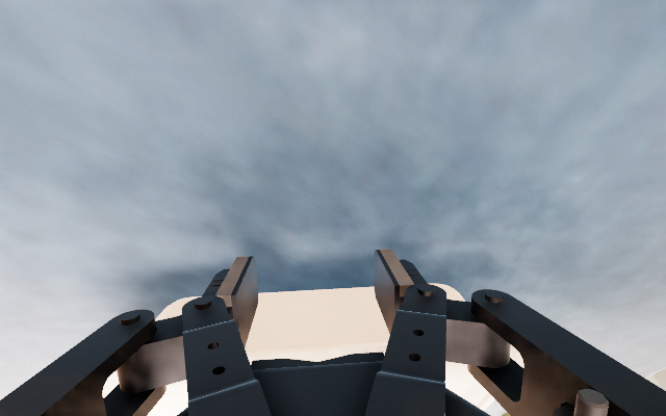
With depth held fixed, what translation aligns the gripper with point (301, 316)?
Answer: left by 0.7 centimetres; down by 2.4 centimetres
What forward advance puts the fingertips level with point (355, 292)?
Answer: 2.5 centimetres
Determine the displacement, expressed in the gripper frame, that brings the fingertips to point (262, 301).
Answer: left by 2.6 centimetres; down by 2.2 centimetres; forward by 2.3 centimetres
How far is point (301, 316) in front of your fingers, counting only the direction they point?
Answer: 1.0 centimetres
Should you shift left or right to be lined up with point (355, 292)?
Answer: right
